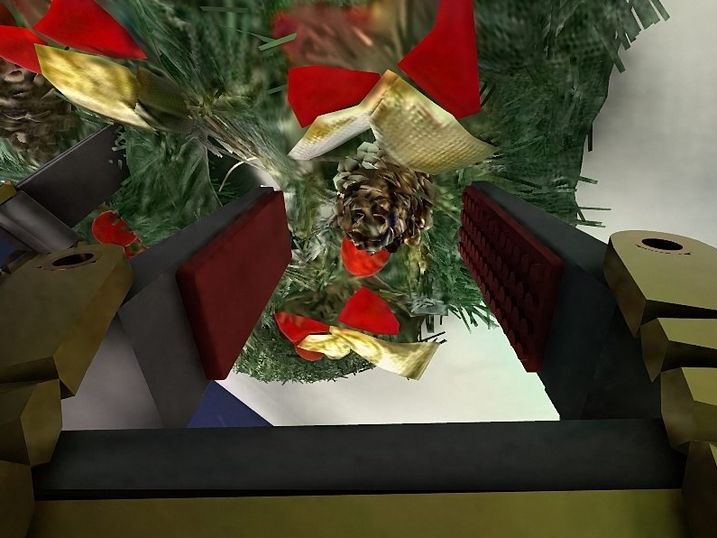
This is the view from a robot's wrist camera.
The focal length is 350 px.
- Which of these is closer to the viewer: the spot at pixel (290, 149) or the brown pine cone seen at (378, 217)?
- the brown pine cone seen at (378, 217)
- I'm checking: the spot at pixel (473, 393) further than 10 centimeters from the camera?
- yes
